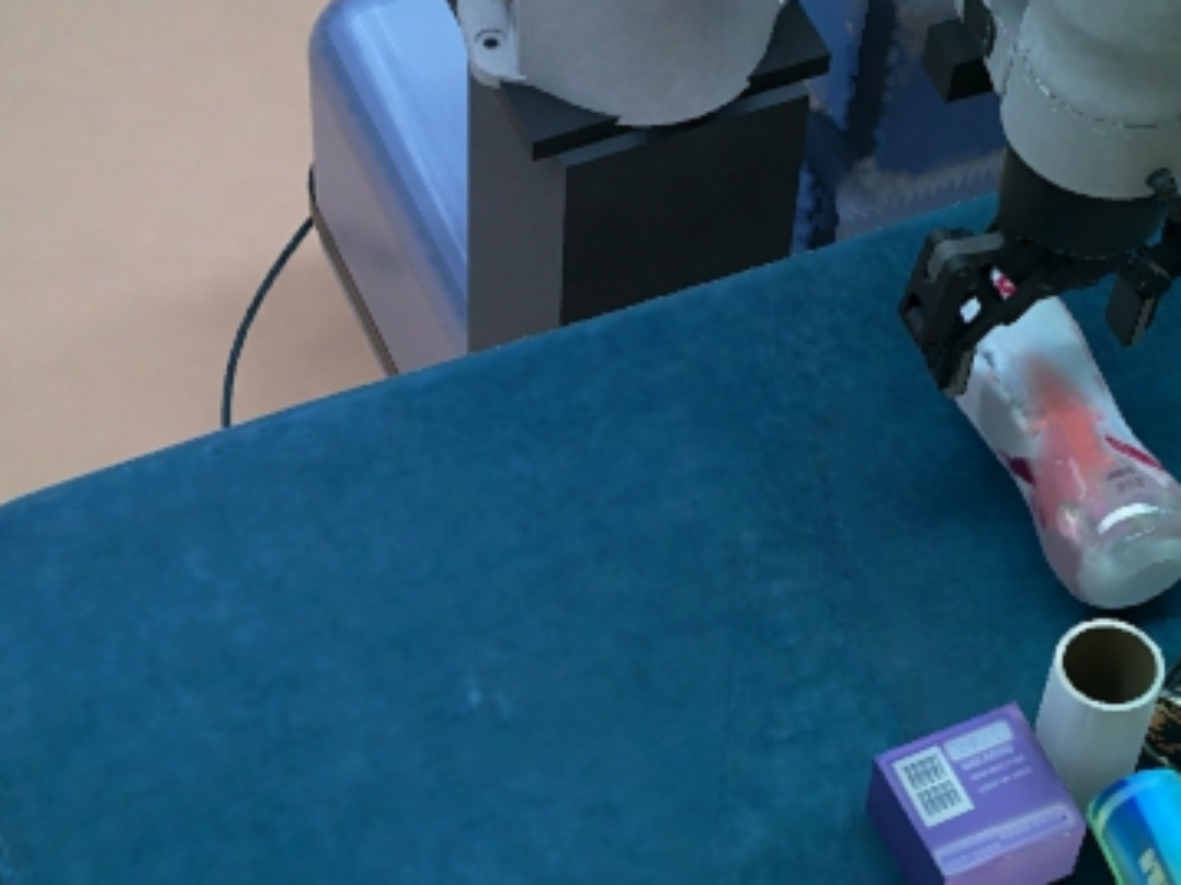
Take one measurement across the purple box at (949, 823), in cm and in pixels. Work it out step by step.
Physical size ≈ 8.3 cm
Edges: (888, 848), (1062, 780)
Size in the image = sqrt((1062 - 888)^2 + (848 - 780)^2) = 187 px
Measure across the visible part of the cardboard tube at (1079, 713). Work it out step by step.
Physical size ≈ 4.5 cm
Edges: (1043, 703), (1144, 733)
Size in the image = sqrt((1144 - 1043)^2 + (733 - 703)^2) = 105 px
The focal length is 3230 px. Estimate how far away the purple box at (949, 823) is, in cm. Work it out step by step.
Depth = focal length * physical size / size in the image = 3230 * 8.3 / 187 = 143.4 cm
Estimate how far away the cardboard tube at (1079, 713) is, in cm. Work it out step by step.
Depth = focal length * physical size / size in the image = 3230 * 4.5 / 105 = 138.4 cm
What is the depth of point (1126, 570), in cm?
147.0
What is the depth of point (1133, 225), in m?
1.386
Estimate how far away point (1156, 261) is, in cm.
148.6
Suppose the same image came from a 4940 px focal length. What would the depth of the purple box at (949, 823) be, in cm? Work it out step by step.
Depth = focal length * physical size / size in the image = 4940 * 8.3 / 187 = 219.3 cm
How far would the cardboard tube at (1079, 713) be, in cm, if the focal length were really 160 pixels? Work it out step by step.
Depth = focal length * physical size / size in the image = 160 * 4.5 / 105 = 6.9 cm
